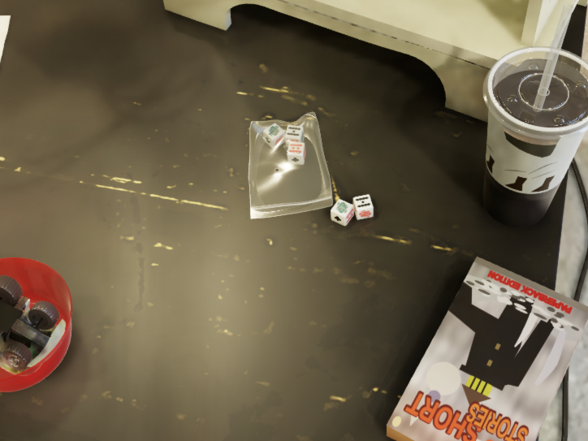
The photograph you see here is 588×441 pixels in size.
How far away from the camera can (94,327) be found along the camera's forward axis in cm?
81.8

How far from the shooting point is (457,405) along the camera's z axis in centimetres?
73.9

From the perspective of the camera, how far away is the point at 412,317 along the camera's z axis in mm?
809

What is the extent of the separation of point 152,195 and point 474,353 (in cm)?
34.1

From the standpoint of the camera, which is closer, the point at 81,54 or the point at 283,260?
the point at 283,260

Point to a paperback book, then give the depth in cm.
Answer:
(507,384), 74.6 cm

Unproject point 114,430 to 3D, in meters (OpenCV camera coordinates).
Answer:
(-0.147, 0.172, 0.763)

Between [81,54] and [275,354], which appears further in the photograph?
[81,54]

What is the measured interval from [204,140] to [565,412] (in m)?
0.574

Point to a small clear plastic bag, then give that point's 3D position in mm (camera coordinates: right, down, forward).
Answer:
(312,183), at (17, -35, 884)

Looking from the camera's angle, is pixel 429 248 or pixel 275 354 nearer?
pixel 275 354

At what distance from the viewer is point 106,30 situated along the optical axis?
1033 mm

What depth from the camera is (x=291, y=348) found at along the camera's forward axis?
0.798 m

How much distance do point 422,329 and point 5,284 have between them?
357mm

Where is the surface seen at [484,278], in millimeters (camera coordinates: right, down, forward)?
(162, 50, 798)

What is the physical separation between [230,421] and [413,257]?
0.727 ft

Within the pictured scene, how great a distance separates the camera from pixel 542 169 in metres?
0.769

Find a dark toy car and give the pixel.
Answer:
(0, 330)

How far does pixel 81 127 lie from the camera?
95.2 centimetres

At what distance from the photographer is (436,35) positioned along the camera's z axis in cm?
88.1
